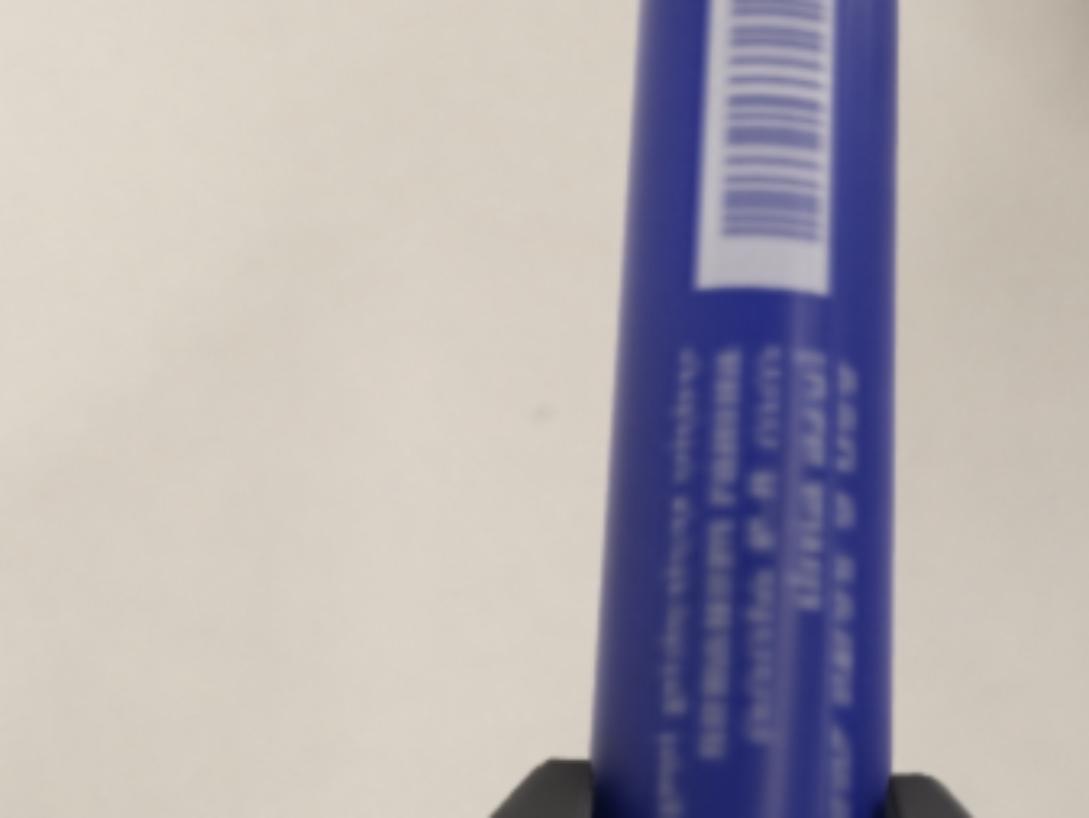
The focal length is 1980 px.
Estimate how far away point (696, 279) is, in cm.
11.1
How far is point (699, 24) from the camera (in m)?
0.12
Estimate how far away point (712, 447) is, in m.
0.11
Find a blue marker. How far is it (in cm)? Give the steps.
Position in the image: (806, 147)
Endpoints: (607, 483), (895, 494)
Size in the image = sqrt((895 - 607)^2 + (494 - 483)^2) = 288 px
True size: about 1.6 cm
Distance from the camera = focal length * true size / size in the image = 1980 * 1.6 / 288 = 11.0 cm
